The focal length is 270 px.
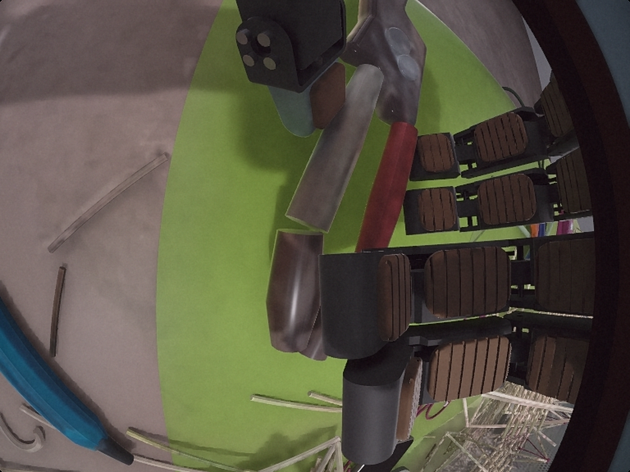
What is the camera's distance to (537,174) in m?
0.078

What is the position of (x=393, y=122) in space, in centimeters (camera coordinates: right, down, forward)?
(3.5, -5.0, 10.9)

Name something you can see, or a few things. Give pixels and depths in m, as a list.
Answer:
- stick [135,434]: 0.095 m

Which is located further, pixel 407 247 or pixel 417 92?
pixel 417 92

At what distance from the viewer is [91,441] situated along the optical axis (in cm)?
7.3

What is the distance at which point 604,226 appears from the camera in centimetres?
2.4

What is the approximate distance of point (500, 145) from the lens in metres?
0.088

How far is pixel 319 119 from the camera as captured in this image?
0.080 m

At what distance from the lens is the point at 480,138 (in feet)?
0.314

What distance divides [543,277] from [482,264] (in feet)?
0.060

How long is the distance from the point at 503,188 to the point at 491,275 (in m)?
0.048

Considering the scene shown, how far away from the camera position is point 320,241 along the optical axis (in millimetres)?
88

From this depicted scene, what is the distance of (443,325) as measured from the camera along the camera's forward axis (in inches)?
2.83

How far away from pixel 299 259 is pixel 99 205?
84 millimetres

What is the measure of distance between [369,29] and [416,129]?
0.160 ft

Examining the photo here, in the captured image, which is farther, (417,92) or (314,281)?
(417,92)

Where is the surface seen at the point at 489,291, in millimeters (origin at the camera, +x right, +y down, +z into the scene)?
(46, 15, 60)
